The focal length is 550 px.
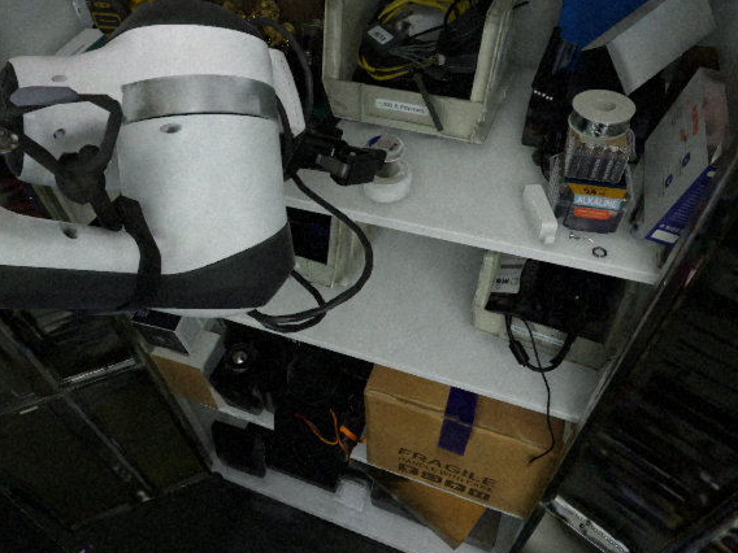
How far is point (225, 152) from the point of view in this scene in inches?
11.13

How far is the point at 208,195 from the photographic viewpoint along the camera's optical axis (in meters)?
0.280

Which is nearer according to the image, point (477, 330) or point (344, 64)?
point (344, 64)

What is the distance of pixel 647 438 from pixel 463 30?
543mm

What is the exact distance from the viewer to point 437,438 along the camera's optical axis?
3.351ft

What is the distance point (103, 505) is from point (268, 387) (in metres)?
0.780

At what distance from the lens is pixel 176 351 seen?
3.920 feet

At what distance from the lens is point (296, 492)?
161.1cm

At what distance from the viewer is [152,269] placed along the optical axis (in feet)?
0.813

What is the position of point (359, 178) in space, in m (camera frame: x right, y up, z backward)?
(-0.009, 0.090, -0.500)

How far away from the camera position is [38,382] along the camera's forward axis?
3.524 feet

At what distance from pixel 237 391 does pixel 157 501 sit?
2.877 ft

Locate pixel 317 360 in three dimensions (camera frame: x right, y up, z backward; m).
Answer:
(-0.104, -0.167, -1.102)

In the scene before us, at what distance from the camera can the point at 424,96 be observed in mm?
644

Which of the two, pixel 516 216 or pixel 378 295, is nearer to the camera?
pixel 516 216

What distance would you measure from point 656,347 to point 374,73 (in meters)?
0.444

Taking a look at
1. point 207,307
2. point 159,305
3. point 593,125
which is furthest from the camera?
point 593,125
